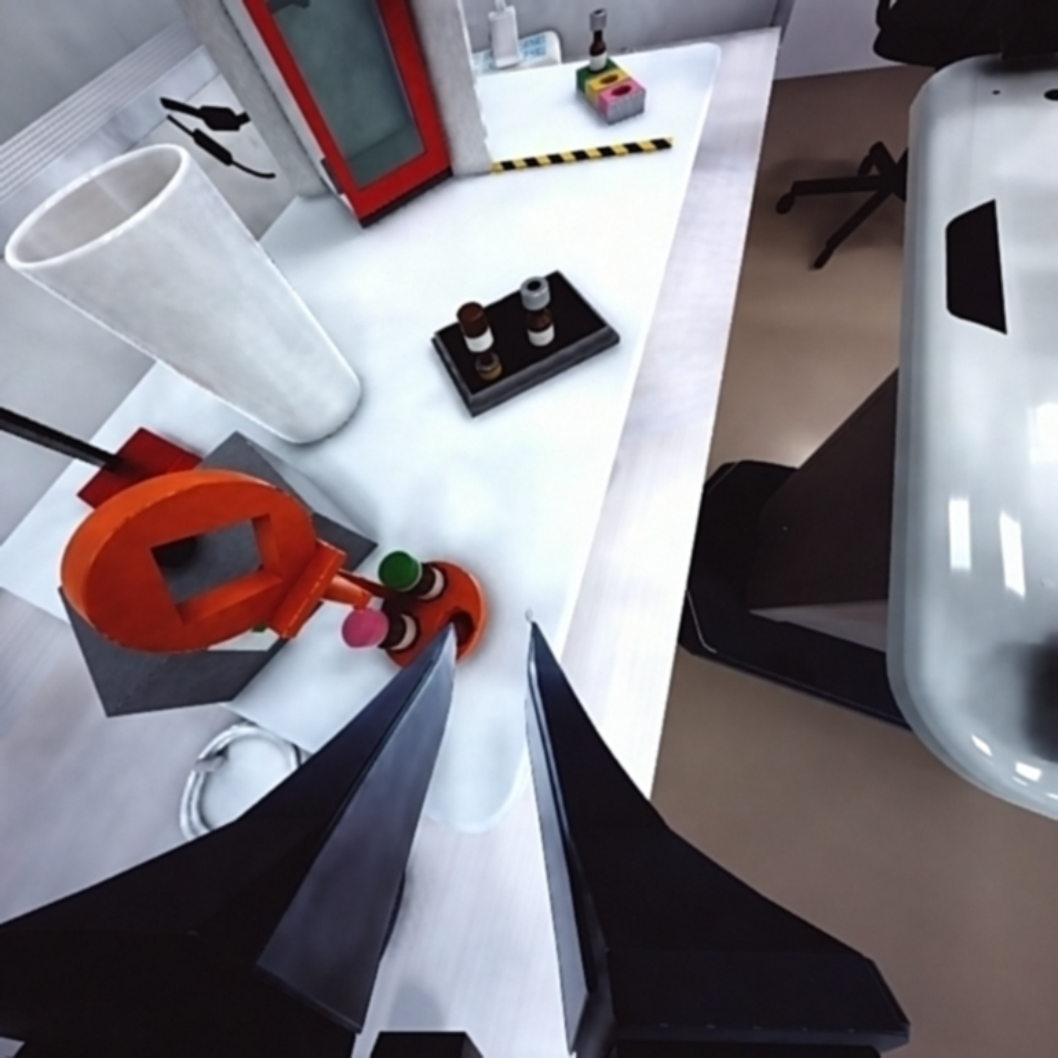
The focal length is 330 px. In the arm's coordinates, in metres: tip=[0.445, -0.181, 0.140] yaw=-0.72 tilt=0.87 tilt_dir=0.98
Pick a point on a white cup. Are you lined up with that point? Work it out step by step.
White cup: at (186, 301)
Where the gripper would land if it went straight down: (525, 642)
Gap right in the image ≈ -0.134 m
Gap up in the image ≈ 0.142 m
Image right, in the arm's axes = (cos(yaw), sin(yaw)) = (cos(-0.72), sin(-0.72)) = (0.752, -0.659)
Image up, in the arm's axes = (-sin(yaw), cos(yaw)) = (0.659, 0.752)
Move = gap right · image right + gap up · image up = -0.134 · (0.752, -0.659) + 0.142 · (0.659, 0.752) = (-0.007, 0.195) m
New position = tip + move = (0.445, -0.181) + (-0.007, 0.195) = (0.438, 0.014) m
Length of the move = √((-0.007)² + 0.195²) = 0.195 m
Lined up (within 0.02 m)? 0.195 ≥ 0.02, so no
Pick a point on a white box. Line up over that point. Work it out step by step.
White box: at (383, 108)
Where the gripper would land if it went straight down: (525, 642)
Gap right in the image ≈ -0.109 m
Gap up in the image ≈ 0.430 m
Image right, in the arm's axes = (cos(yaw), sin(yaw)) = (cos(-0.72), sin(-0.72)) = (0.752, -0.659)
Image up, in the arm's axes = (-sin(yaw), cos(yaw)) = (0.659, 0.752)
Move = gap right · image right + gap up · image up = -0.109 · (0.752, -0.659) + 0.430 · (0.659, 0.752) = (0.201, 0.395) m
New position = tip + move = (0.445, -0.181) + (0.201, 0.395) = (0.646, 0.214) m
Length of the move = √(0.201² + 0.395²) = 0.443 m
Already lined up (within 0.02 m)? 0.443 ≥ 0.02, so no
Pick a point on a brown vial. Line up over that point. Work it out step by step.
Brown vial: at (478, 340)
Where the gripper would land if it went straight down: (525, 642)
Gap right in the image ≈ -0.020 m
Gap up in the image ≈ 0.167 m
Image right, in the arm's axes = (cos(yaw), sin(yaw)) = (cos(-0.72), sin(-0.72)) = (0.752, -0.659)
Image up, in the arm's axes = (-sin(yaw), cos(yaw)) = (0.659, 0.752)
Move = gap right · image right + gap up · image up = -0.020 · (0.752, -0.659) + 0.167 · (0.659, 0.752) = (0.095, 0.139) m
New position = tip + move = (0.445, -0.181) + (0.095, 0.139) = (0.540, -0.042) m
Length of the move = √(0.095² + 0.139²) = 0.168 m
Already lined up (within 0.02 m)? 0.168 ≥ 0.02, so no
